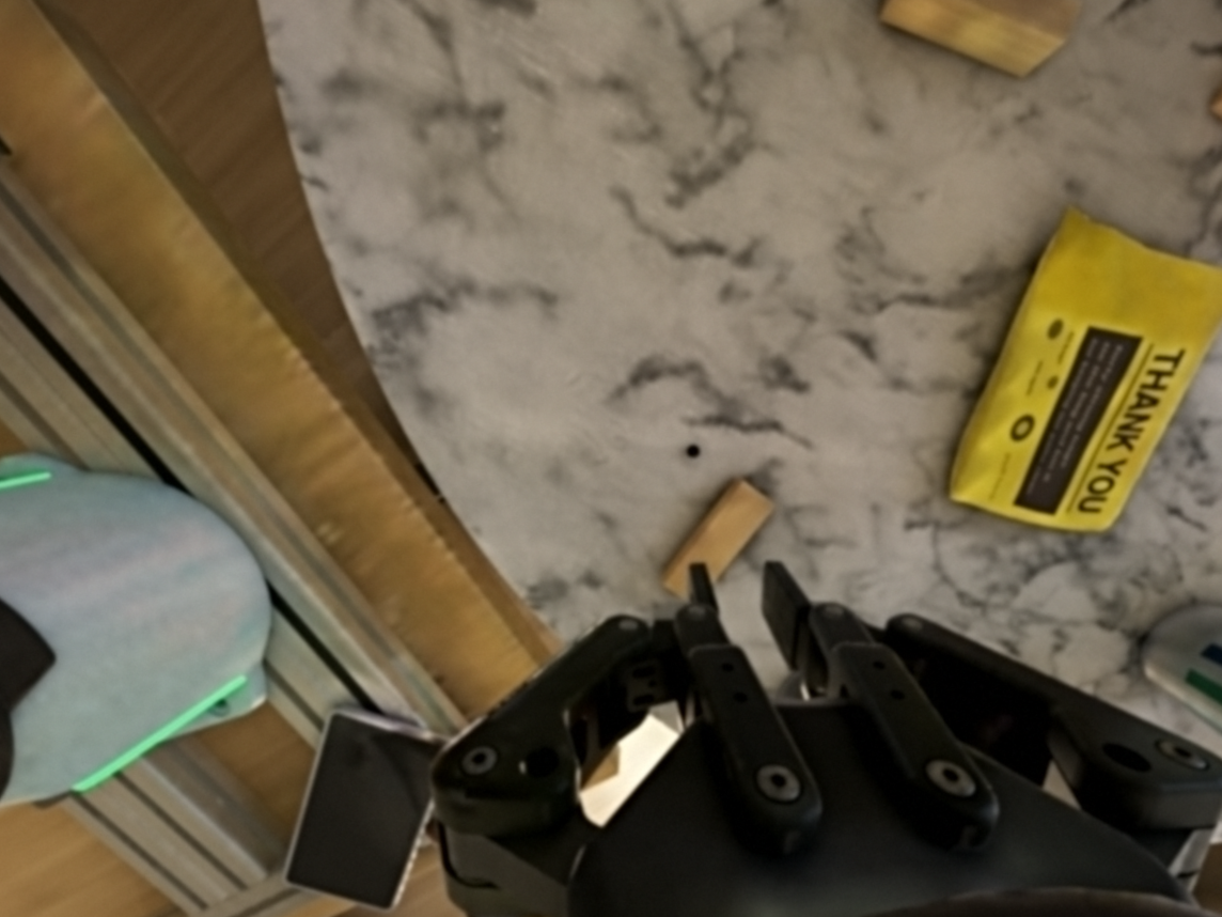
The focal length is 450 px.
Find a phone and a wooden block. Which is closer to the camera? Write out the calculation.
Phone: at (363, 794), depth ≈ 30.1 cm
Wooden block: at (748, 506), depth ≈ 25.1 cm
Comparison: 25.1 < 30.1
Closer to the camera: wooden block
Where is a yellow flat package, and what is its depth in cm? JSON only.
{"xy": [1081, 338], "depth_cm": 22.7}
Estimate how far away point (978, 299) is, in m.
0.239
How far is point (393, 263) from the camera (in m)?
0.231
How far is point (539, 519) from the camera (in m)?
0.267
